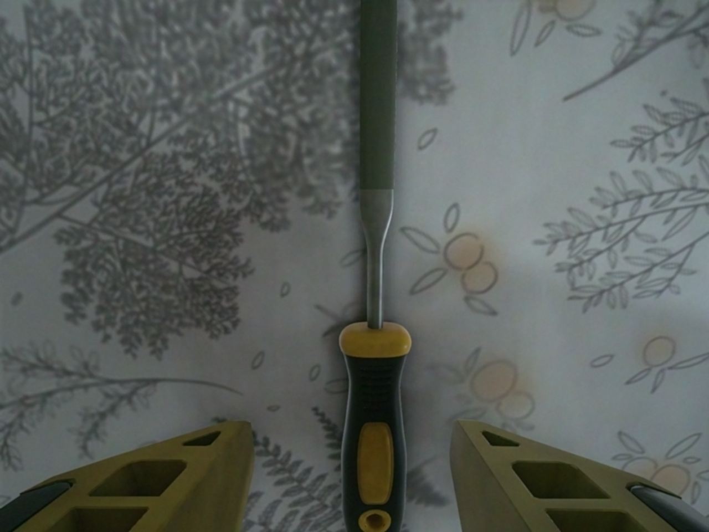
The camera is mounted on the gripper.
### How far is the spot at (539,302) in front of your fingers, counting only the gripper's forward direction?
About 2.0 cm.

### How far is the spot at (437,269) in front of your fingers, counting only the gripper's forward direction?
About 2.2 cm.

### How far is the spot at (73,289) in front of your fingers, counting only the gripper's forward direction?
About 2.1 cm.

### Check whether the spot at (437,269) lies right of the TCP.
yes

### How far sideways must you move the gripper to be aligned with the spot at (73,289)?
Close to 7.2 cm to the left.

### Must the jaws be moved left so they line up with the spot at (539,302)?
no

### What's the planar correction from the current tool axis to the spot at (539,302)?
Move 4.7 cm to the right and 2.5 cm up.

